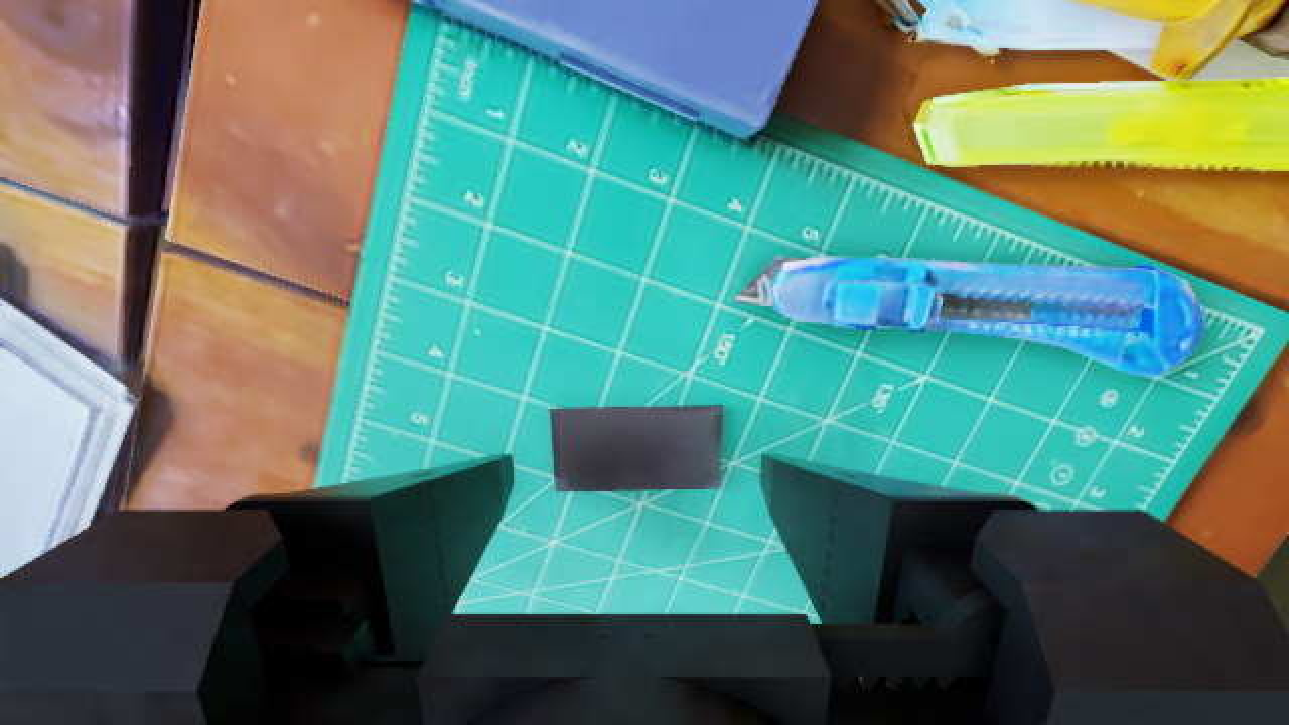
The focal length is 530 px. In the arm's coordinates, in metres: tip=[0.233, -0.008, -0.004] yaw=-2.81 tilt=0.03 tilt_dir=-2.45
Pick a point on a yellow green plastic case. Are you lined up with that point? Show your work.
Yellow green plastic case: at (1227, 127)
Going straight down, the gripper lands at: (636, 446)
Gap right in the image ≈ 0.169 m
Gap up in the image ≈ 0.101 m
Image right, in the arm's axes = (cos(yaw), sin(yaw)) = (cos(-2.81), sin(-2.81)) = (-0.946, -0.326)
Image up, in the arm's axes = (-sin(yaw), cos(yaw)) = (0.326, -0.946)
Move = gap right * image right + gap up * image up = 0.169 * (-0.946, -0.326) + 0.101 * (0.326, -0.946) = (-0.127, -0.151) m
Target = tip + move = (0.233, -0.008) + (-0.127, -0.151) = (0.106, -0.159) m
Distance to move = sqrt((-0.127)^2 + (-0.151)^2) = 0.197 m
Lined up (within 0.02 m)? 0.197 >= 0.02, so no
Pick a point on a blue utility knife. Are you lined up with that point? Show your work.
Blue utility knife: at (1155, 319)
Going straight down, the gripper lands at: (636, 446)
Gap right in the image ≈ 0.163 m
Gap up in the image ≈ 0.046 m
Image right, in the arm's axes = (cos(yaw), sin(yaw)) = (cos(-2.81), sin(-2.81)) = (-0.946, -0.326)
Image up, in the arm's axes = (-sin(yaw), cos(yaw)) = (0.326, -0.946)
Move = gap right * image right + gap up * image up = 0.163 * (-0.946, -0.326) + 0.046 * (0.326, -0.946) = (-0.139, -0.097) m
Target = tip + move = (0.233, -0.008) + (-0.139, -0.097) = (0.094, -0.105) m
Distance to move = sqrt((-0.139)^2 + (-0.097)^2) = 0.169 m
Lined up (within 0.02 m)? 0.169 >= 0.02, so no
